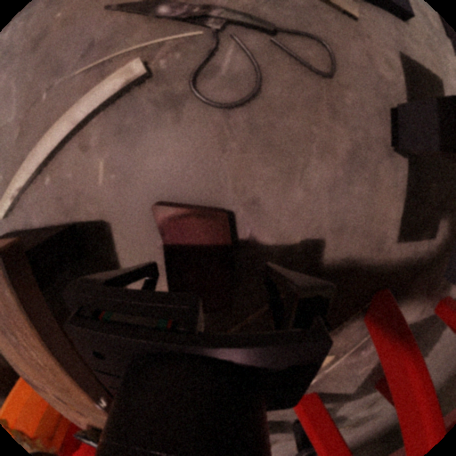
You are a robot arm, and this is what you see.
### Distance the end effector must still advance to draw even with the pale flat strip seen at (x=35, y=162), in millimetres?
9 millimetres

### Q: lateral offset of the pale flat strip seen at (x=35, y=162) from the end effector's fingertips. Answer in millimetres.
left 176 millimetres

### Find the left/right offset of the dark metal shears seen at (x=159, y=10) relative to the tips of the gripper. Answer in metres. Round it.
left 0.04 metres

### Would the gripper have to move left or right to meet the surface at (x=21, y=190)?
left

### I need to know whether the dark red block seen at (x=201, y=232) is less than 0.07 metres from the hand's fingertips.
yes

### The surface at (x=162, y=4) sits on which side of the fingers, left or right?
left

